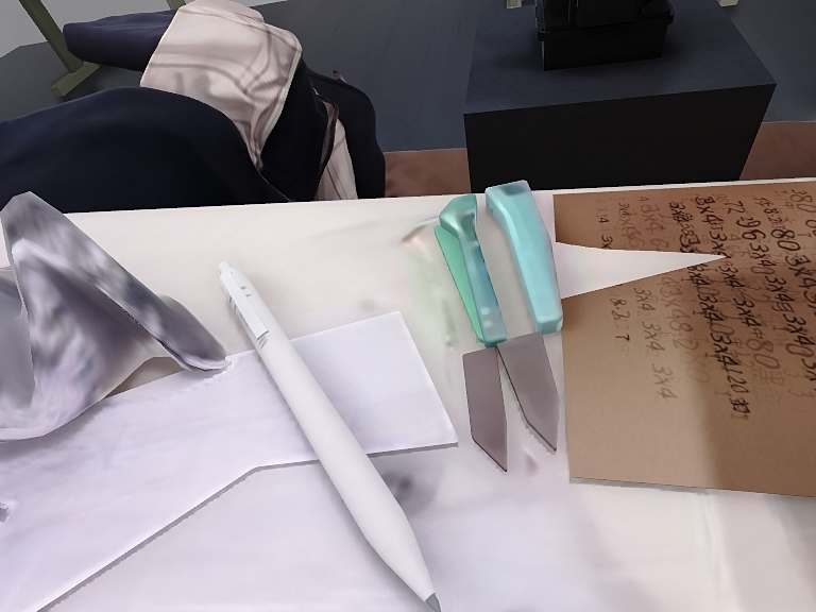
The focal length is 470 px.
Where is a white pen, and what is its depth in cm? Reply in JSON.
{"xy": [300, 391], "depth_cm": 13.2}
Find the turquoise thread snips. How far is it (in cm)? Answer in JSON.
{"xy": [464, 269], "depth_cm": 16.4}
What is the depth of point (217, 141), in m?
0.365
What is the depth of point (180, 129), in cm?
33.5
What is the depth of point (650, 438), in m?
0.116
